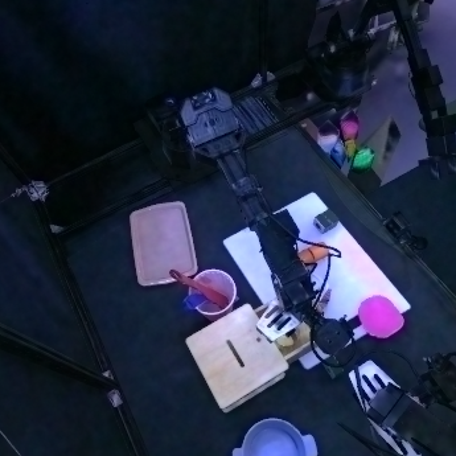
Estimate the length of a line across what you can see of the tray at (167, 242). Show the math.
Physical size ≈ 15.2 cm
Edge pixels: (133, 248), (192, 238)
Size in the image = √((192 - 133)² + (248 - 238)²) = 60 px
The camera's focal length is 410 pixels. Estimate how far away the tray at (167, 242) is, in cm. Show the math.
Depth = focal length × physical size / size in the image = 410 × 15.2 / 60 = 103.9 cm
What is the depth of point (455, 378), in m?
0.583
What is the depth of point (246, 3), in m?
1.043
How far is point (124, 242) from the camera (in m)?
1.074
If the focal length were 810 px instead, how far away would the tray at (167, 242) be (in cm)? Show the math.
Depth = focal length × physical size / size in the image = 810 × 15.2 / 60 = 205.2 cm
